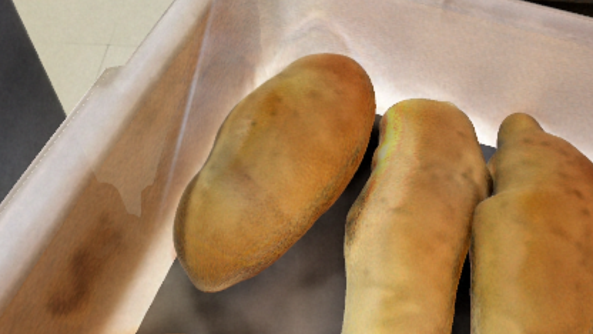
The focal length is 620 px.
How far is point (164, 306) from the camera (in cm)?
27.6
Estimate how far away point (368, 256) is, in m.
0.27
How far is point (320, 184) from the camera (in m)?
0.28
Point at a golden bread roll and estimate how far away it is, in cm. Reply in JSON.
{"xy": [396, 297], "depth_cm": 25.1}
